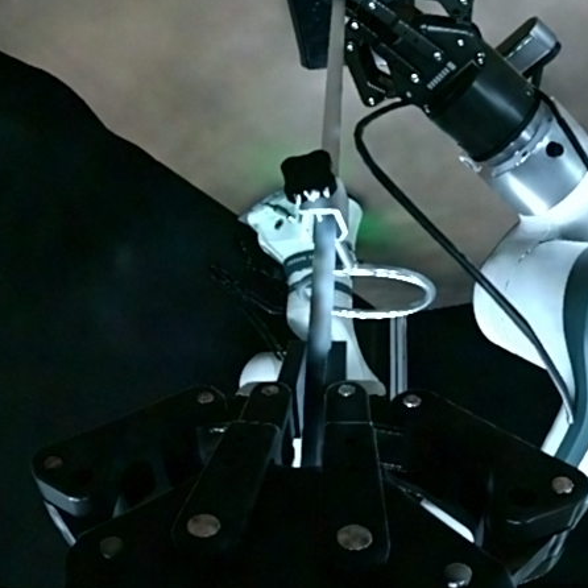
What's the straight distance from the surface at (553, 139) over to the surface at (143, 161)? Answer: 63.6 cm
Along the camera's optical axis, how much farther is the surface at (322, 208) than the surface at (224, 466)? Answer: 7.4 cm
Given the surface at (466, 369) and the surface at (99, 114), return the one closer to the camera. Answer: the surface at (99, 114)
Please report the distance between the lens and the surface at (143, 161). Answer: 67.8 cm
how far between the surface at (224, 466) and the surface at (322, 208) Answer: 10.3 cm
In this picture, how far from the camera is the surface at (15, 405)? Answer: 46.9 cm
